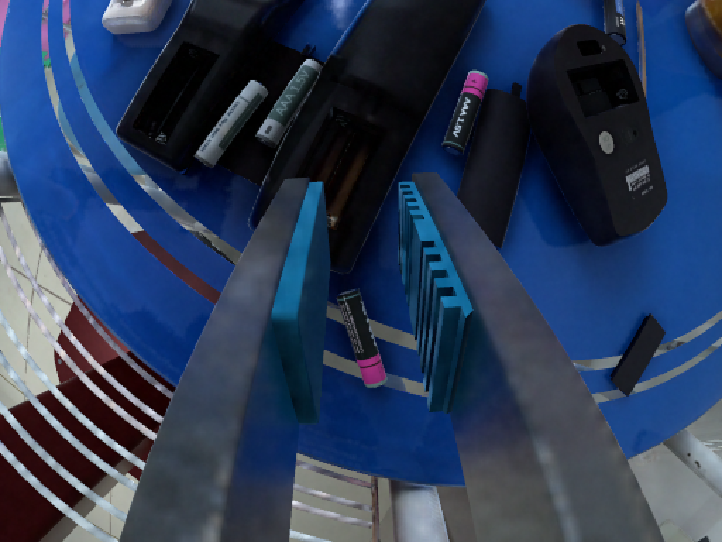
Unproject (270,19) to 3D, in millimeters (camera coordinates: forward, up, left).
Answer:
(137, 115, 42)

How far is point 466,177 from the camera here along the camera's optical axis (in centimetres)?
15.7

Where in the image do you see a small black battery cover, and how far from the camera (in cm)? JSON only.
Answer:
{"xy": [645, 336], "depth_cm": 16.6}

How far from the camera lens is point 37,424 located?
278mm

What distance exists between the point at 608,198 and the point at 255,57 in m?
0.170

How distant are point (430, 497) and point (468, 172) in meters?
0.162

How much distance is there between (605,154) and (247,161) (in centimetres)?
15.7

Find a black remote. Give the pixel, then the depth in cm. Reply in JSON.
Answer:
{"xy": [191, 109], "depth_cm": 14.1}

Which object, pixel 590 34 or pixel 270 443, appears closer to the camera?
pixel 270 443

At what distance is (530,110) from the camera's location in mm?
138

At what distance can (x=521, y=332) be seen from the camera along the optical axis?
0.034 meters

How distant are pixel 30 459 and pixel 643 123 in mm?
559

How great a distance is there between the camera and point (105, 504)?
0.330 ft

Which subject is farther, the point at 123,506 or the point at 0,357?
the point at 123,506

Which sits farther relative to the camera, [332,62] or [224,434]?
[332,62]

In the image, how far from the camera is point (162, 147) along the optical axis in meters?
0.142

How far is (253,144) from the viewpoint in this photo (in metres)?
0.155

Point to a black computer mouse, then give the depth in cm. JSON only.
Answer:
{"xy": [605, 93], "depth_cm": 13.7}

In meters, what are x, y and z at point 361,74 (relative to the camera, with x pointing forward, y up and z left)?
(0.138, 0.082, 0.000)

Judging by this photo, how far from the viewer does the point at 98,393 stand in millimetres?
146
